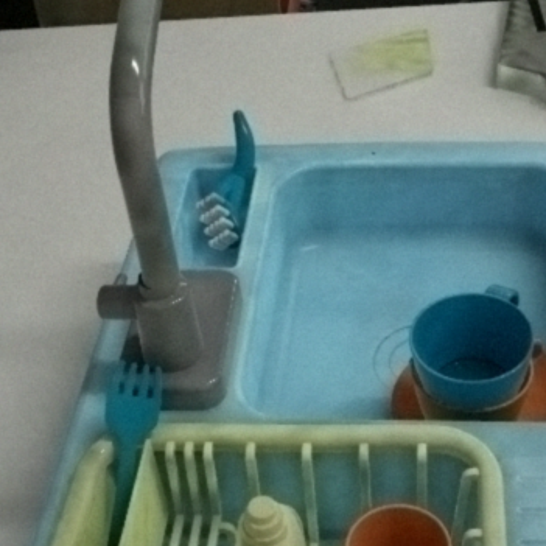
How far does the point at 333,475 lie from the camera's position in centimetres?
51.0

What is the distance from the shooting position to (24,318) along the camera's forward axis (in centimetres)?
73.2

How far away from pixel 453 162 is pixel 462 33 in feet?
1.12

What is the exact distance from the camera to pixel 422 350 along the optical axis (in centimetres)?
55.0

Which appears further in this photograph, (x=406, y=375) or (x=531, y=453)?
(x=406, y=375)

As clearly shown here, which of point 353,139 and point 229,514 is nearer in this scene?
point 229,514

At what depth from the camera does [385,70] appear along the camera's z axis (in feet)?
3.01

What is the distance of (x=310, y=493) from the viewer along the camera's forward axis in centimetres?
50.4

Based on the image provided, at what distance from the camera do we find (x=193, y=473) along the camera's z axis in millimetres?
504

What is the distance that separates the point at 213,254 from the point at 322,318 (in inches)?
2.86

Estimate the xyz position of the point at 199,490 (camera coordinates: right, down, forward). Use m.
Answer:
(-0.033, 0.098, 0.515)

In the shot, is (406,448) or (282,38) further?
(282,38)

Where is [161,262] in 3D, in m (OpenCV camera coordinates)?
(-0.048, -0.005, 0.486)

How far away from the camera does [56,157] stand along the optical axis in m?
0.87

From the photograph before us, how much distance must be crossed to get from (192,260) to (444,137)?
275mm

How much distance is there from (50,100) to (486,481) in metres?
0.59

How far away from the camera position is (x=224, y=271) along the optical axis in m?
0.57
